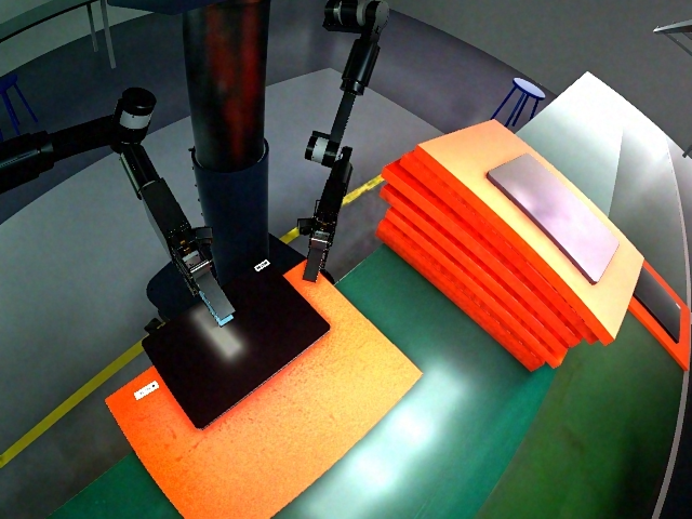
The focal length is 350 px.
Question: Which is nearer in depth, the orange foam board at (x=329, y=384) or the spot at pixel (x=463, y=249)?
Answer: orange foam board at (x=329, y=384)

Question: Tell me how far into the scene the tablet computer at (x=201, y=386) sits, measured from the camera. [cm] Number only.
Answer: 43.4

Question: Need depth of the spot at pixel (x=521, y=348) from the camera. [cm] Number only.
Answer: 55.3

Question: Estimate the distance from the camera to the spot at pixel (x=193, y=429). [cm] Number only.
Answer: 40.4

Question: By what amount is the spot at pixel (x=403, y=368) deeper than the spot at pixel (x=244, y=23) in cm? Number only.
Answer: 12.2

